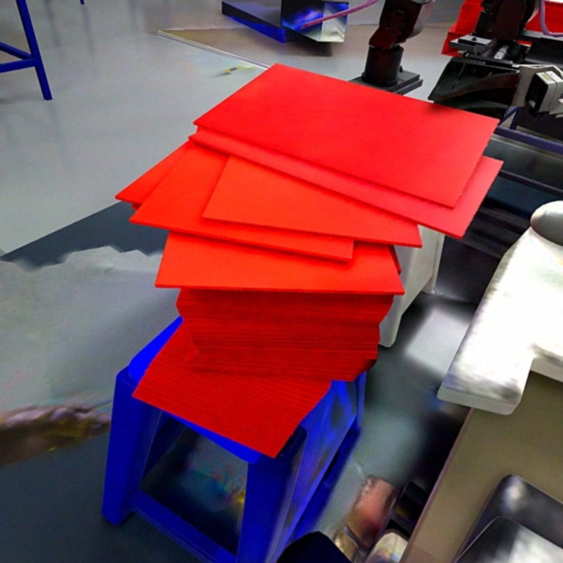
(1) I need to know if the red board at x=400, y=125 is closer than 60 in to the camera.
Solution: yep
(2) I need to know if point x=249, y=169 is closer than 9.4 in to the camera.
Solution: nope
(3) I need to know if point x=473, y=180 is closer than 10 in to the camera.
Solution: nope
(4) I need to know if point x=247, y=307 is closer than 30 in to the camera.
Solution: yep
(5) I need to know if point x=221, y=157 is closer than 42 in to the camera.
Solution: yep
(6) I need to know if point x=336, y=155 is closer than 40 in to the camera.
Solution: yep
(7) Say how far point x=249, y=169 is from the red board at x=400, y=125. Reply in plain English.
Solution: The Euclidean distance from point x=249, y=169 to the red board at x=400, y=125 measures 9.1 in.
